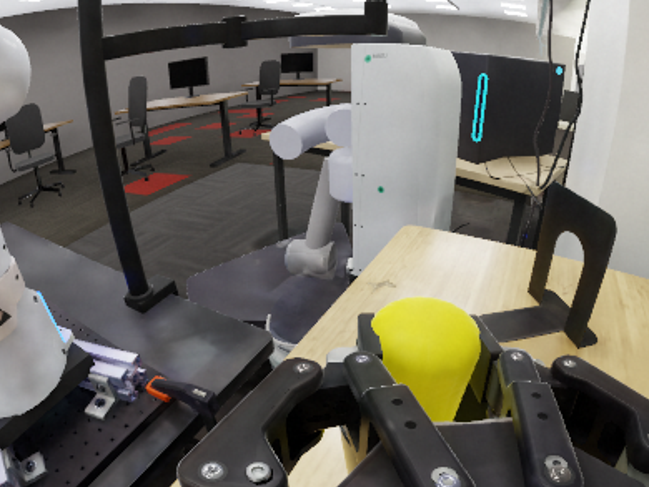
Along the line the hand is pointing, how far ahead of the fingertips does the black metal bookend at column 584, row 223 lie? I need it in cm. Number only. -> 19.8
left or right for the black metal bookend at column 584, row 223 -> right
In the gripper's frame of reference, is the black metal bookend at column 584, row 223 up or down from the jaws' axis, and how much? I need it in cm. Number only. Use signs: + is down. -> -1.6
